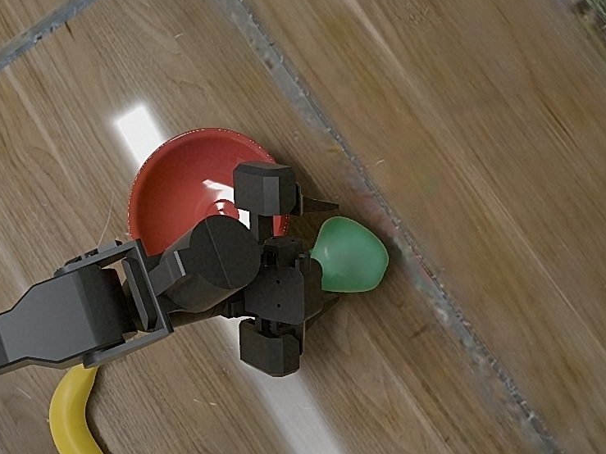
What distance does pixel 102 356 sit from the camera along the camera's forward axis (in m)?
0.616

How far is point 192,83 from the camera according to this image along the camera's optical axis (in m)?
0.878

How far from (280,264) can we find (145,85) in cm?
32.7

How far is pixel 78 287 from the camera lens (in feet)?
2.019

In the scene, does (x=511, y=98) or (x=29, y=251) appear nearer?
(x=511, y=98)

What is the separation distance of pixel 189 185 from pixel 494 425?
0.378 meters

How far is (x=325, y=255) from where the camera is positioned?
75.8 centimetres

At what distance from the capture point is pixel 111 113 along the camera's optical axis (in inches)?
35.15

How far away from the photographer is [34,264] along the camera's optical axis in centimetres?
89.1

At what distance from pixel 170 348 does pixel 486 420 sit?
0.318 metres

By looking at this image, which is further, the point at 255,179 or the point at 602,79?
the point at 602,79

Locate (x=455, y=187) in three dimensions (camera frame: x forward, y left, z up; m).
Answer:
(0.812, -0.147, 0.038)

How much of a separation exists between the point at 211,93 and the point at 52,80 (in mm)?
182

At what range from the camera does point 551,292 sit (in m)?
0.783

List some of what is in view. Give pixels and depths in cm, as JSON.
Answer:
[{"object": "banana", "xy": [72, 449], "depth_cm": 82.3}, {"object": "green apple", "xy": [344, 247], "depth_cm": 75.9}]

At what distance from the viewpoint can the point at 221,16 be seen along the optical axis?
2.887 ft

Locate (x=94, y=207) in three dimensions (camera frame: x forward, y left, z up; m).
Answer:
(0.884, 0.219, 0.020)

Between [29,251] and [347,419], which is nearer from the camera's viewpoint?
[347,419]
